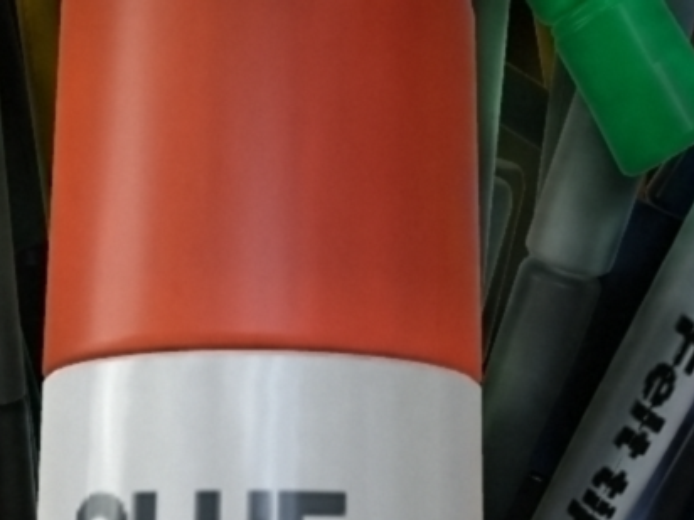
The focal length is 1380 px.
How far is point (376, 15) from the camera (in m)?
0.08
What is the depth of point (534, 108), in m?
0.19
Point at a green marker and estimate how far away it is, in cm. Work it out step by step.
Pixel: (651, 120)
Edges: (579, 89), (683, 32)
Apparent span = √((683 - 579)² + (89 - 32)²) = 119 px
Real span ≈ 1.3 cm
Depth = focal length × real span / apparent span = 1380 × 1.3 / 119 = 15.1 cm
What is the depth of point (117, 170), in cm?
7.6
